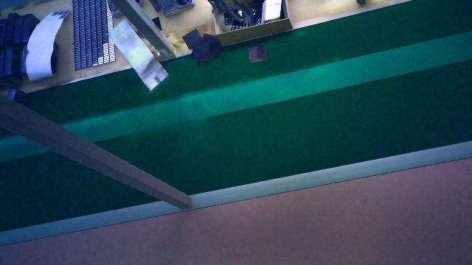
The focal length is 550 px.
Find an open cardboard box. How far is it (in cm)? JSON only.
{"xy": [262, 31], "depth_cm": 171.0}
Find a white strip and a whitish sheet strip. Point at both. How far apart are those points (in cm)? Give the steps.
White strip: at (37, 37), depth ≈ 186.6 cm
Whitish sheet strip: at (139, 51), depth ≈ 183.2 cm
Gap in the image plane ≈ 35.2 cm
Depth gap = 186.6 - 183.2 = 3.4 cm
Distance = sqrt(gap in the image plane^2 + depth gap^2) = sqrt(35.2^2 + 3.4^2) = 35.4 cm
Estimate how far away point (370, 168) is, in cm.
154.8
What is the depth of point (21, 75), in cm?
191.2
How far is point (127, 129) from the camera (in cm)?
176.8
